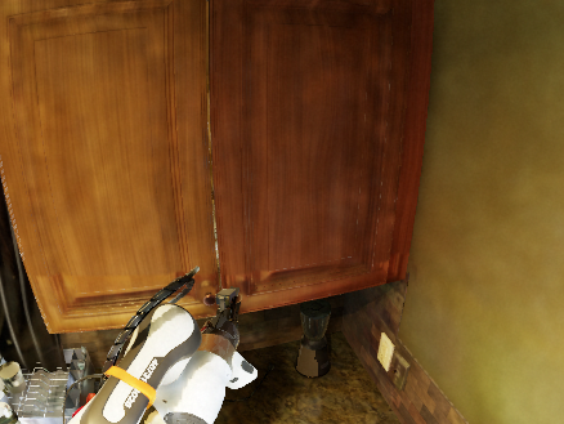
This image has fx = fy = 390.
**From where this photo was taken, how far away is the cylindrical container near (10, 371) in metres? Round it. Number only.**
1.12

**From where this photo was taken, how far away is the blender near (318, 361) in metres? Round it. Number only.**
1.31

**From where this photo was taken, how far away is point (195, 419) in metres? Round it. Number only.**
0.51

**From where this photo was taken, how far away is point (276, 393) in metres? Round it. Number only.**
1.26

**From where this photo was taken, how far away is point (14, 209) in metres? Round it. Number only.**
0.65

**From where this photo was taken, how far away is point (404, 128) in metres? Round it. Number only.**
0.85

